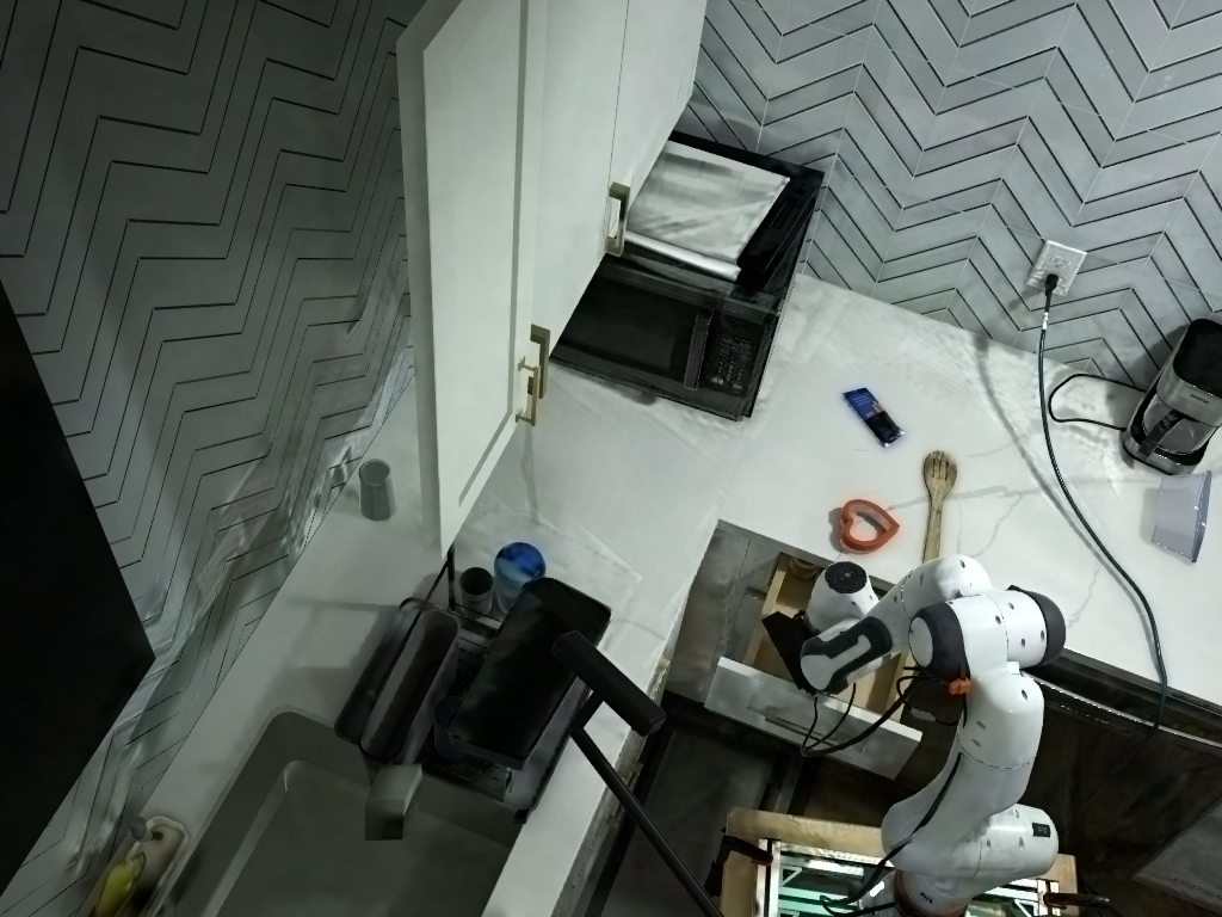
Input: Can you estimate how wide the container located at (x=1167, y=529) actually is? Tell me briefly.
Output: Measured across, the container located at (x=1167, y=529) comes to 0.3ft.
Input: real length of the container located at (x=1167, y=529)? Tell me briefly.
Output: A ruler laid along the container located at (x=1167, y=529) would read about 0.5ft.
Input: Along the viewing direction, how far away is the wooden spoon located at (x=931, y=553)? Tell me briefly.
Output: The distance from the camera to the wooden spoon located at (x=931, y=553) is 8.4ft.
